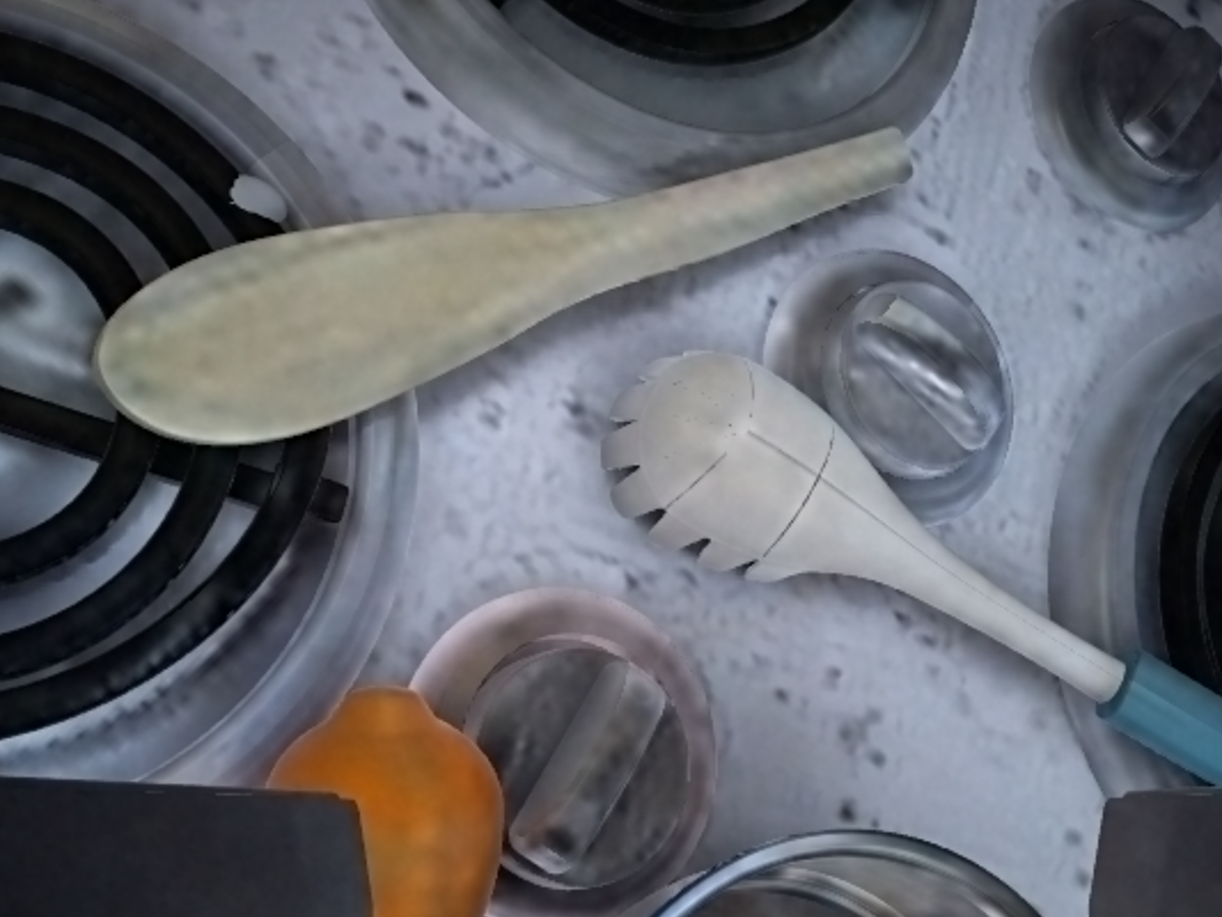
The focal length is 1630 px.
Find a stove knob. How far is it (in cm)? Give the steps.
Position in the image: (604, 787)
Endpoints: (551, 651), (616, 882)
Apparent span = sqrt((616 - 551)^2 + (882 - 651)^2) = 240 px
Actual span: about 3.6 cm
Depth = focal length * actual span / apparent span = 1630 * 3.6 / 240 = 24.4 cm
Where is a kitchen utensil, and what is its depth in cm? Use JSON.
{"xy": [714, 441], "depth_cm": 26.1}
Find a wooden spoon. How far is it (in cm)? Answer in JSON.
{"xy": [177, 356], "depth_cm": 22.3}
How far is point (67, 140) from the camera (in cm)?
22.7
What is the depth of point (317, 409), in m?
0.232
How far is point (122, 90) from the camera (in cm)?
23.2
